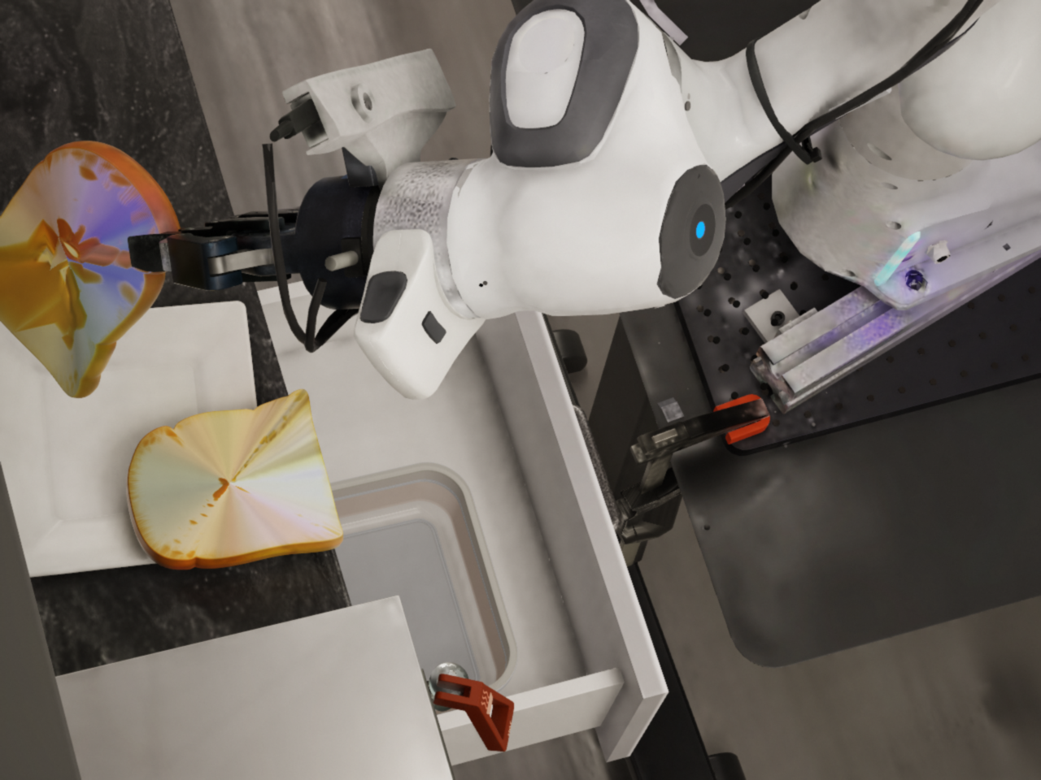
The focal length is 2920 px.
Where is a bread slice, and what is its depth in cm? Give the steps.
Position in the image: (59, 209)
Edge pixels: (3, 211), (148, 309)
Size in pixels = sqrt((148 - 3)**2 + (309 - 211)**2) = 175 px
True size ~ 10.8 cm
Distance = focal length * true size / size in pixels = 2920 * 10.8 / 175 = 180.2 cm
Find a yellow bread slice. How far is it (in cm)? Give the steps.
Position in the image: (241, 480)
Edge pixels: (130, 514), (325, 466)
Size in pixels = sqrt((325 - 130)**2 + (514 - 466)**2) = 201 px
True size ~ 13.2 cm
Distance = focal length * true size / size in pixels = 2920 * 13.2 / 201 = 191.8 cm
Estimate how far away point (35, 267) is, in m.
1.721
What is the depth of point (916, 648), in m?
2.906
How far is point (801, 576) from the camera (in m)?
2.120
